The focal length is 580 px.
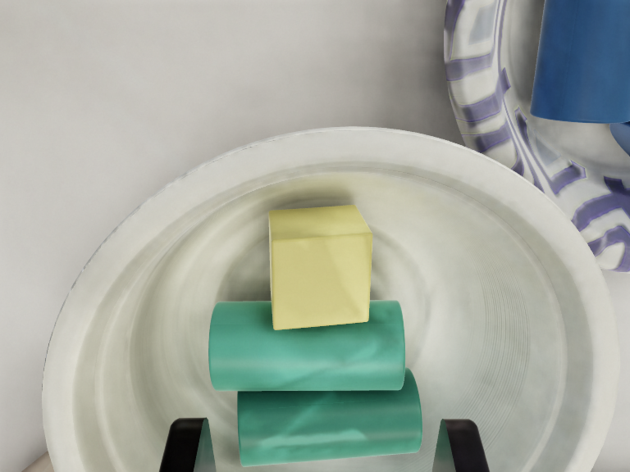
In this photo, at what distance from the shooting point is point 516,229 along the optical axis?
151mm

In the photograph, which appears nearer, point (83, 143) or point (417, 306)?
point (83, 143)

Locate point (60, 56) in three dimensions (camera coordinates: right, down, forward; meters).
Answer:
(-0.078, -0.055, 0.178)

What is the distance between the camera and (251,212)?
18.8cm

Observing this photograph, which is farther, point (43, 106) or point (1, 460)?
point (1, 460)

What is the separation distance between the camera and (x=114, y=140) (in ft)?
0.614

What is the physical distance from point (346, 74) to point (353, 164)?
60 mm

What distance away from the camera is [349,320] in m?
0.173

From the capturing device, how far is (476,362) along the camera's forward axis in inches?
8.10

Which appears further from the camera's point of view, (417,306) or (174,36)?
(417,306)

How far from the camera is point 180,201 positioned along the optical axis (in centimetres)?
13.2

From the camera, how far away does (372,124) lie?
0.630 feet

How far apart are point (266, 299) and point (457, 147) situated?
9.3 centimetres

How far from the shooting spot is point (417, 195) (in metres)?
0.177

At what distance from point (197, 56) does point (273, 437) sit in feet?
0.403

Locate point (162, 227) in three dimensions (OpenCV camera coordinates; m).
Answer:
(-0.035, -0.002, 0.134)

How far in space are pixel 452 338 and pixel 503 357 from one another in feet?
0.071
